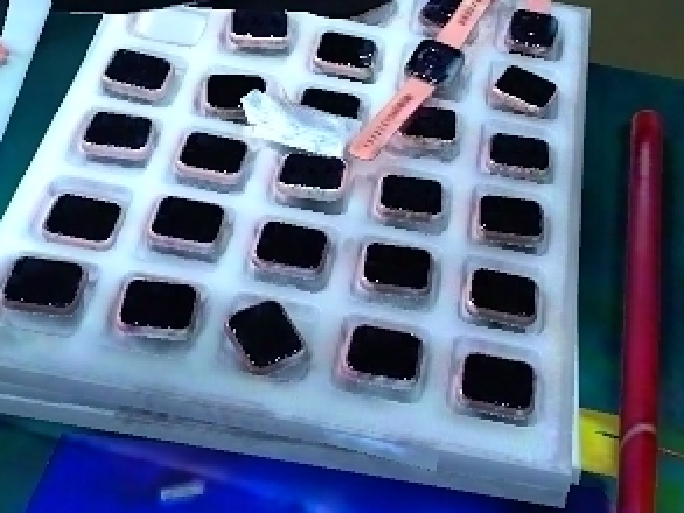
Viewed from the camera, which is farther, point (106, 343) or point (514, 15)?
point (514, 15)

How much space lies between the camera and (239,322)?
60.3cm

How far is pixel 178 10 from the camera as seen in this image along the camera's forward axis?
0.791 metres

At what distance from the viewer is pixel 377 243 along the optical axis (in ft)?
2.132

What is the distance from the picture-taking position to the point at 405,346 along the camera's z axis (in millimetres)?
601

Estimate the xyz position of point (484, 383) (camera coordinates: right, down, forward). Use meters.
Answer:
(0.079, 0.071, 0.590)

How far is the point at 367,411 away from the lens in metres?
0.578

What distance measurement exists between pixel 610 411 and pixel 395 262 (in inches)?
6.27

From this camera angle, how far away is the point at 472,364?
1.959ft

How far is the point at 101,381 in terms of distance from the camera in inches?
22.74

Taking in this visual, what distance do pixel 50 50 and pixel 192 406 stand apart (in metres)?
0.352

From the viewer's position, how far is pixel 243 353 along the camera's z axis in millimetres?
592

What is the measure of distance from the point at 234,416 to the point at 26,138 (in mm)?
284

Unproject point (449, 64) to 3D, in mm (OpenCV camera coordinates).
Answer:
(77, -137, 757)

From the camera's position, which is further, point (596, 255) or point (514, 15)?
point (514, 15)

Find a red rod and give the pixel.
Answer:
(645, 250)

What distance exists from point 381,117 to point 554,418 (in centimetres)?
23.7
